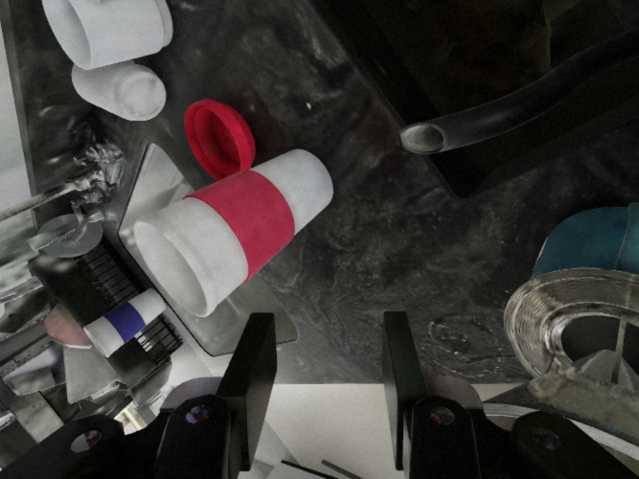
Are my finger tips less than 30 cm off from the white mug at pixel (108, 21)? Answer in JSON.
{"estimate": false}
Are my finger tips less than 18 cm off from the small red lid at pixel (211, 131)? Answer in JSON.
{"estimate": false}
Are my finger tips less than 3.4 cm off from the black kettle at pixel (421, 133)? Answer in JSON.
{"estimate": false}
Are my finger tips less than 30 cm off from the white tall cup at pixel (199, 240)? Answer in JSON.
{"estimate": true}
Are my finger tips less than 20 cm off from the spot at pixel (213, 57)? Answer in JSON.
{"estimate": false}
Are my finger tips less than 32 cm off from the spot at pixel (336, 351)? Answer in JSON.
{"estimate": false}
